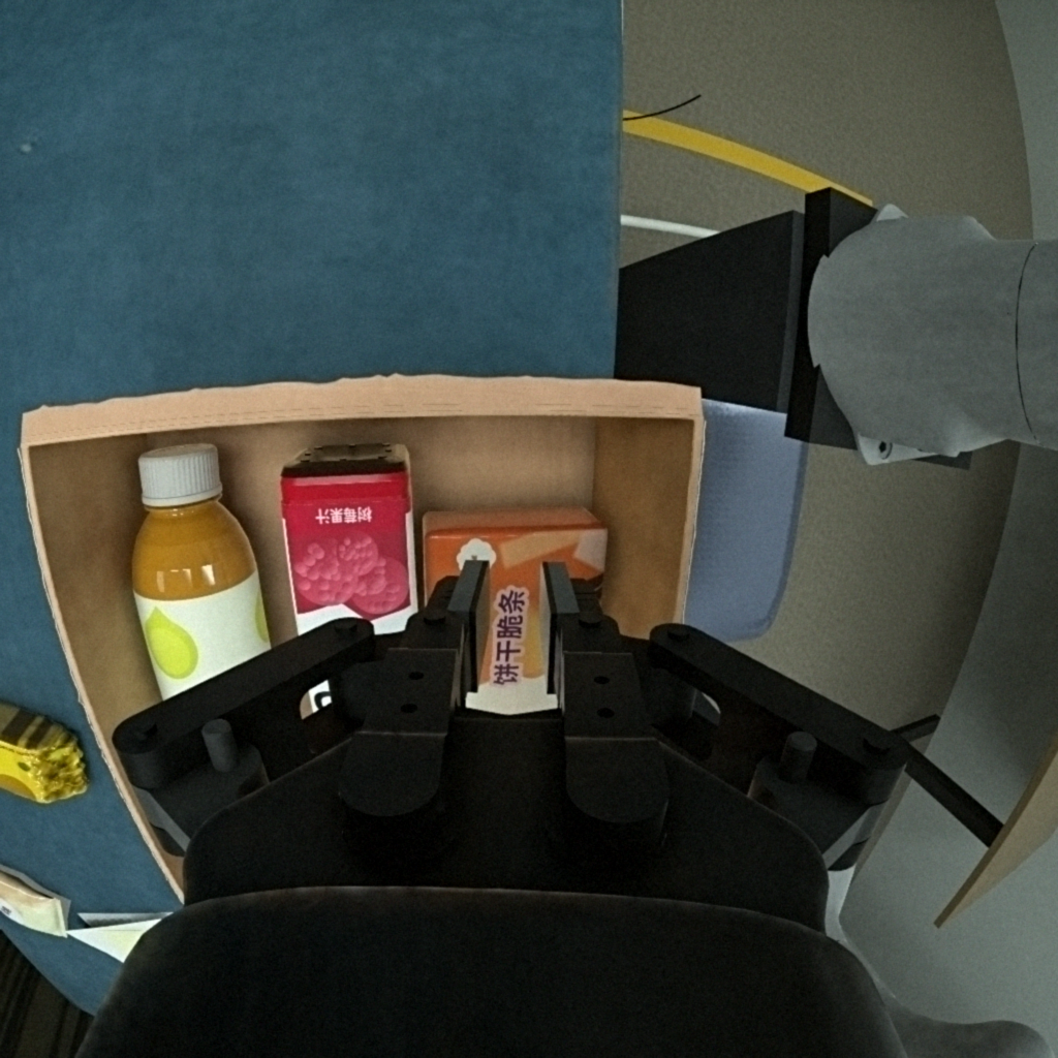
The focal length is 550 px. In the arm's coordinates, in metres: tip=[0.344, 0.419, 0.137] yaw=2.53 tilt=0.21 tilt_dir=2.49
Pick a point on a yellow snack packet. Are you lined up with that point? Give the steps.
Yellow snack packet: at (43, 749)
Going straight down, the gripper lands at: (460, 484)
Error right in the picture ≈ -0.305 m
Error up in the picture ≈ -0.161 m
Picture right, in the arm's axes = (cos(yaw), sin(yaw)) = (cos(2.53), sin(2.53)) = (-0.819, 0.574)
Picture up, in the arm's axes = (-sin(yaw), cos(yaw)) = (-0.574, -0.819)
Move = error right × picture right + error up × picture up = -0.305 × (-0.819, 0.574) + (-0.161) × (-0.574, -0.819) = (0.342, -0.043) m
Target = tip + move = (0.344, 0.419) + (0.342, -0.043) = (0.686, 0.376) m
Length of the move = √(0.342² + (-0.043)²) = 0.345 m
Lined up (within 0.02 m)? 0.345 ≥ 0.02, so no
